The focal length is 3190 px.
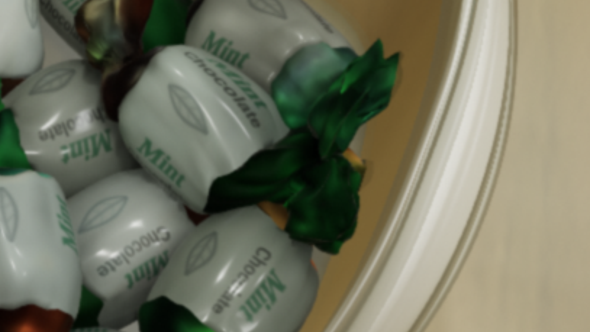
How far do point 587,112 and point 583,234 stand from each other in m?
0.020

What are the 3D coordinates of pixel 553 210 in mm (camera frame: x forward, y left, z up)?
(479, -39, -7)

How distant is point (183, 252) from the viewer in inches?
17.69

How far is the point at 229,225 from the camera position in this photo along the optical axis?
44.9cm

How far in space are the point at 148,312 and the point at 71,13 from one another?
0.157ft

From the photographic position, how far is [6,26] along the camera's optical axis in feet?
1.521

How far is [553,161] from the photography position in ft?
1.580

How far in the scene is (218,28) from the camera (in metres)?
0.461

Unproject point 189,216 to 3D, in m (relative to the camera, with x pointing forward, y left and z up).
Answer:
(0.458, 0.015, -0.007)

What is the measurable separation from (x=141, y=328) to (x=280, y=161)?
0.031 metres

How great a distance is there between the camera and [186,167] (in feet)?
1.483

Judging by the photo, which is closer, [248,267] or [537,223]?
[248,267]

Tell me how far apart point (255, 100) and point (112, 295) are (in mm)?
34

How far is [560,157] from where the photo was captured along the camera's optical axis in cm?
48.2

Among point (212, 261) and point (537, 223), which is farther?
point (537, 223)

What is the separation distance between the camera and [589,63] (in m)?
0.487

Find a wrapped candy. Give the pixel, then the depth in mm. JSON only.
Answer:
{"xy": [326, 74], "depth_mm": 454}
